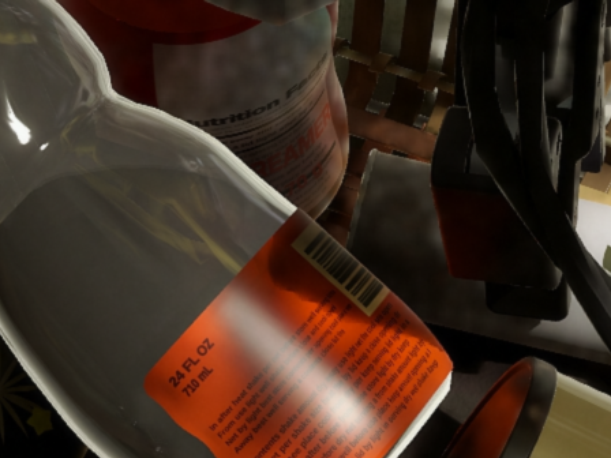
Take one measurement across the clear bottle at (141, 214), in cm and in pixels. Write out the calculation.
Actual size ≈ 7.3 cm
Endpoints: (15, 355), (212, 137)
Apparent size = sqrt((212 - 15)^2 + (355 - 137)^2) = 294 px
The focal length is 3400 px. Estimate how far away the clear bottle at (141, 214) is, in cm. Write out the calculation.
Distance = focal length * actual size / apparent size = 3400 * 7.3 / 294 = 84.4 cm
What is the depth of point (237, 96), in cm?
85.6
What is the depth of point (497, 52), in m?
0.789
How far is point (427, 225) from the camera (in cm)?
88.5
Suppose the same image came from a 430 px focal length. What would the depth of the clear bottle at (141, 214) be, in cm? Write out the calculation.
Distance = focal length * actual size / apparent size = 430 * 7.3 / 294 = 10.7 cm
